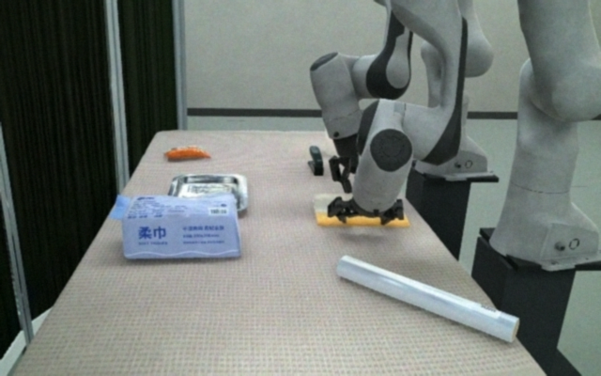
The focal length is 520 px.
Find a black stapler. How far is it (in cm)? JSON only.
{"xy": [316, 171], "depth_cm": 145.7}
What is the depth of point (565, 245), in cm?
100.3
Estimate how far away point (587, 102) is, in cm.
83.6
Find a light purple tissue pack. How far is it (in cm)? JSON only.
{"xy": [189, 218], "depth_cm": 96.0}
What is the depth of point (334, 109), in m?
1.152
